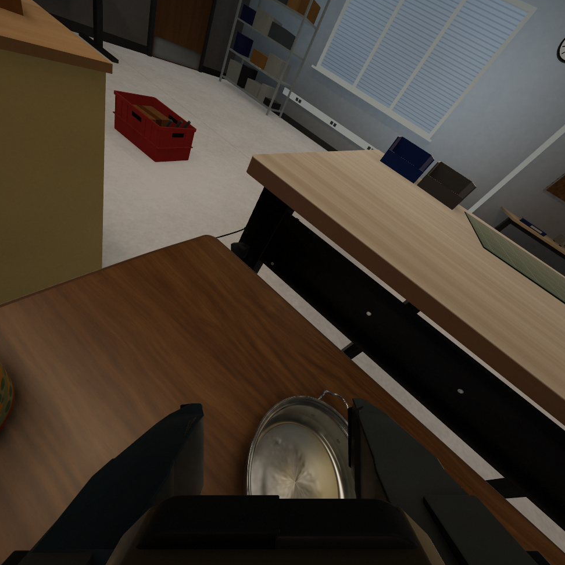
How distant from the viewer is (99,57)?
0.483 m

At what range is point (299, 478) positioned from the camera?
0.197 m

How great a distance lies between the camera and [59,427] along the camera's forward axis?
0.496 ft

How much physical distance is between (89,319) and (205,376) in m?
0.103

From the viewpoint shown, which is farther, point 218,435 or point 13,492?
point 218,435

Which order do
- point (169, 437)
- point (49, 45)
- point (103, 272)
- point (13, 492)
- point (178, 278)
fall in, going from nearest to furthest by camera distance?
point (169, 437) → point (13, 492) → point (103, 272) → point (178, 278) → point (49, 45)

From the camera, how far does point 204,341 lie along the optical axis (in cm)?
22.6

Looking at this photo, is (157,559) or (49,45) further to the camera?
(49,45)

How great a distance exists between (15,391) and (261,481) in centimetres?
16.8

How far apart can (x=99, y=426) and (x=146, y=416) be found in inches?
1.04

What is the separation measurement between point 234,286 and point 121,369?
0.436 feet

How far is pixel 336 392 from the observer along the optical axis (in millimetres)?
260

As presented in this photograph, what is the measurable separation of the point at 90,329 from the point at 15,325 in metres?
0.044

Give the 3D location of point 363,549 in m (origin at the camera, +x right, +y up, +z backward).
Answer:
(0.006, -0.021, -0.022)

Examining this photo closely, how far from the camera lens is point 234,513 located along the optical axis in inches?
0.89

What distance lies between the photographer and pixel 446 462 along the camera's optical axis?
27.1 cm

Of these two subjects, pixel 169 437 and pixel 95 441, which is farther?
pixel 95 441

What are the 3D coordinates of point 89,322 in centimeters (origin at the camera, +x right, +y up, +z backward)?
(-15.4, -2.9, -19.1)

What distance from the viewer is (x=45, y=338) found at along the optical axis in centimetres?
17.2

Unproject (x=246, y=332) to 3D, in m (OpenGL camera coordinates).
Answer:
(-0.039, -0.047, -0.253)

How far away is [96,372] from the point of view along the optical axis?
0.574 feet

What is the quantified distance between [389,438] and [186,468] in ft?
0.176

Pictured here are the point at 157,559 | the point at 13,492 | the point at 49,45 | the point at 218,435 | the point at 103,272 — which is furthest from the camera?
the point at 49,45
